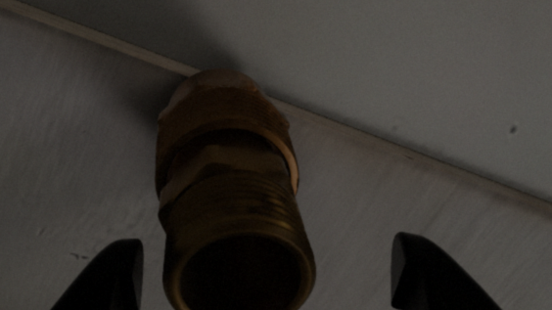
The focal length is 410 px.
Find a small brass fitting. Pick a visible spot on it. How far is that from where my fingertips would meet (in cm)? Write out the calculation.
Where the fingertips would meet: pixel (238, 240), depth ≈ 7.0 cm
Small brass fitting: pixel (217, 222), depth ≈ 6.1 cm
Ahead = object depth - fingertip depth = 6.1 - 7.0 = -0.9 cm
Right of the fingertips ≈ -0.3 cm
Down from the fingertips ≈ -0.6 cm
Distance = √(ahead² + right² + down²) = √((-0.9)² + (-0.3)² + (-0.6)²) = 1.1 cm
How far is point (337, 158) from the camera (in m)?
0.13
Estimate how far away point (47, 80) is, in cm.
11.6
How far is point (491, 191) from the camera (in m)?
0.14
